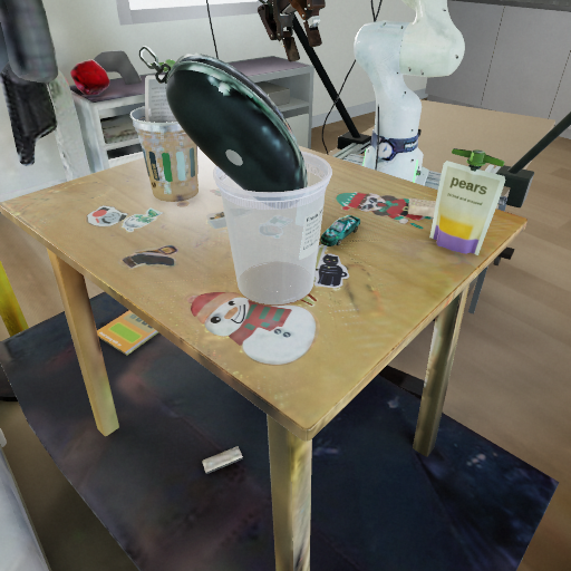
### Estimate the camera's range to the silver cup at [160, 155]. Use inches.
26.5in

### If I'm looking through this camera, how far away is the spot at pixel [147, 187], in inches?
30.1in

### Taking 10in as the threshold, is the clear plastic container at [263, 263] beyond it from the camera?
yes

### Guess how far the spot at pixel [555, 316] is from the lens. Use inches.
78.3in

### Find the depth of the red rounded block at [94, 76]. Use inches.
92.9in

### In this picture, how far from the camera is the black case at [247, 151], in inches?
16.2in

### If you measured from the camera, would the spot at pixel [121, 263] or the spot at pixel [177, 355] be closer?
the spot at pixel [121, 263]

